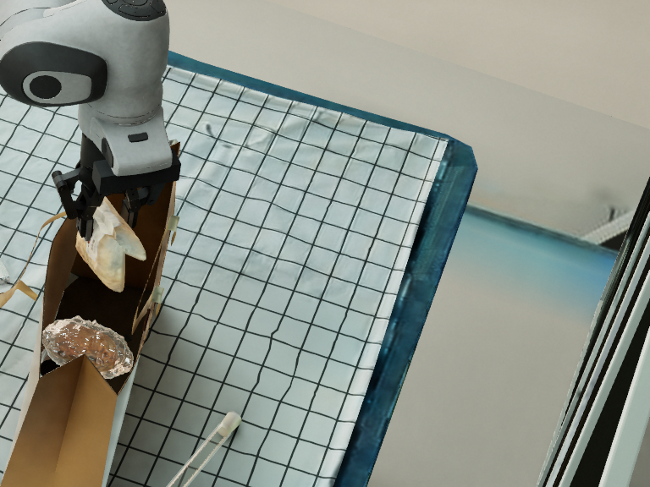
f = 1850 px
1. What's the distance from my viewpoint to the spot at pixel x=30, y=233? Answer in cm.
The depth is 252 cm.
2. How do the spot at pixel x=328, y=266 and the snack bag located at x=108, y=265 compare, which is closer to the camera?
The snack bag located at x=108, y=265 is closer.
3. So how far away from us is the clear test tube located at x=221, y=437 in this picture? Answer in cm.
Around 231 cm.
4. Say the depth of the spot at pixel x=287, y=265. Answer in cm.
I'd estimate 256 cm.
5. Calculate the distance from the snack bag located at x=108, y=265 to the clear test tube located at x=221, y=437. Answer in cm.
~33 cm
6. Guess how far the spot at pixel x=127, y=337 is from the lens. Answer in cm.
It's about 234 cm away.
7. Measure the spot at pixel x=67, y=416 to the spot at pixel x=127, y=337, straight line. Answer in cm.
26 cm
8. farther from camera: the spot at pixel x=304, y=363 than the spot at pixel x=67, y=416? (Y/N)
Y
